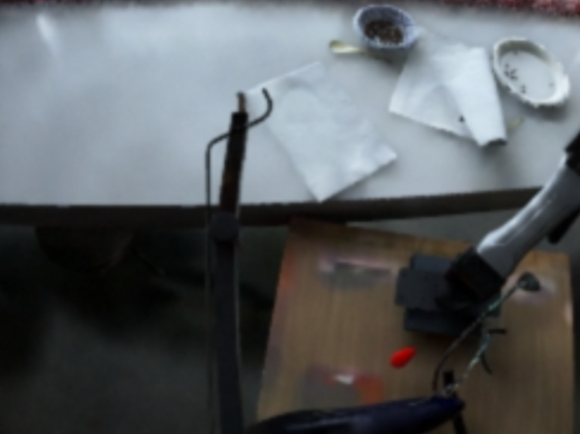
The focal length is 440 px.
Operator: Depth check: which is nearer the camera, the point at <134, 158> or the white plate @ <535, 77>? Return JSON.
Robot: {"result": "point at <134, 158>"}
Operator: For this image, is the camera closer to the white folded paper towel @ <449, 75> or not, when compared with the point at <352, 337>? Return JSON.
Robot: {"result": false}
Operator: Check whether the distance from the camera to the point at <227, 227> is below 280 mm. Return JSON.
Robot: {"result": false}
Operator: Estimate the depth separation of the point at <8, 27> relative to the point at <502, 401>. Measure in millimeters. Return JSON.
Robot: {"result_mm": 208}
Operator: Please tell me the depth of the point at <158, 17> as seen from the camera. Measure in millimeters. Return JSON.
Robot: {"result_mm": 933}
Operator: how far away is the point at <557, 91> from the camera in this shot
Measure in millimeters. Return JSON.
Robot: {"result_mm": 902}
